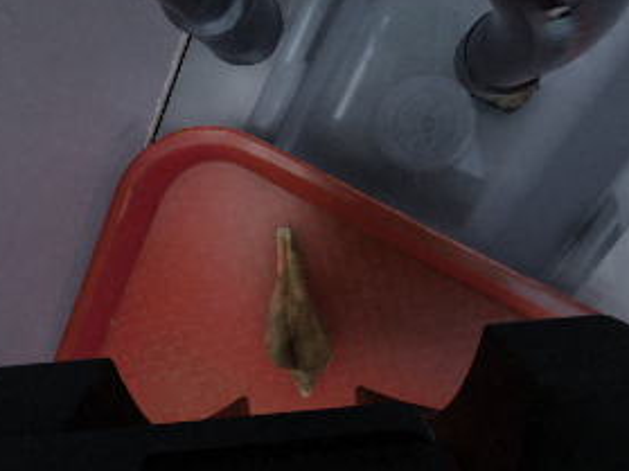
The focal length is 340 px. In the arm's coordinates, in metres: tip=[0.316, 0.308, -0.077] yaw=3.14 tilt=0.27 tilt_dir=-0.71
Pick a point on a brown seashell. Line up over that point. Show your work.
Brown seashell: at (307, 336)
Spot straight below the gripper: (307, 373)
Gap right in the picture ≈ 0.001 m
Gap up in the picture ≈ 0.015 m
Picture right, in the arm's axes = (cos(yaw), sin(yaw)) = (cos(3.14), sin(3.14)) = (-1.000, 0.002)
Picture up, in the arm's axes = (-sin(yaw), cos(yaw)) = (-0.002, -1.000)
Move = gap right × picture right + gap up × picture up = 0.001 × (-1.000, 0.002) + 0.015 × (-0.002, -1.000) = (-0.001, -0.015) m
New position = tip + move = (0.316, 0.308) + (-0.001, -0.015) = (0.315, 0.293) m
Distance to move = √((-0.001)² + (-0.015)²) = 0.015 m
Lined up before moving (within 0.02 m)? 0.015 < 0.02, so yes
